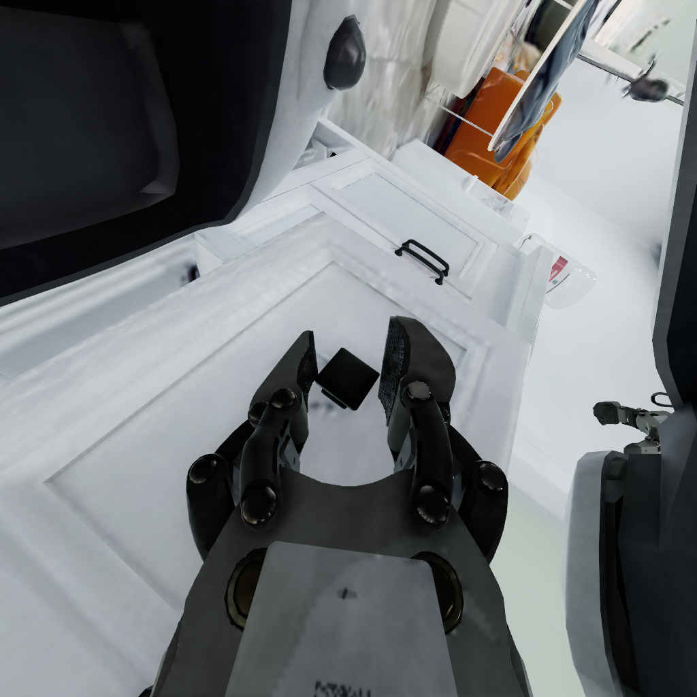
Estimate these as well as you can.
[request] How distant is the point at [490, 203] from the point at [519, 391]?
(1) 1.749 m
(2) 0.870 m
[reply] (1) 1.749 m
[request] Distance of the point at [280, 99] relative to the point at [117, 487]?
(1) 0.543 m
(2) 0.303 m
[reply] (2) 0.303 m
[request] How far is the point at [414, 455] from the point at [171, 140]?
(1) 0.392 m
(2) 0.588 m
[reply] (1) 0.392 m
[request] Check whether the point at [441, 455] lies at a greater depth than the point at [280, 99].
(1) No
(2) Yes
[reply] (1) No
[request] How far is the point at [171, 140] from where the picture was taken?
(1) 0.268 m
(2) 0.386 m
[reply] (1) 0.268 m
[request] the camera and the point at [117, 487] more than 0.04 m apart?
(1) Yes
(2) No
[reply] (1) Yes
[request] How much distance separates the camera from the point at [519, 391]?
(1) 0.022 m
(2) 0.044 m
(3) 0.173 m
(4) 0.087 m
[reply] (3) 0.173 m
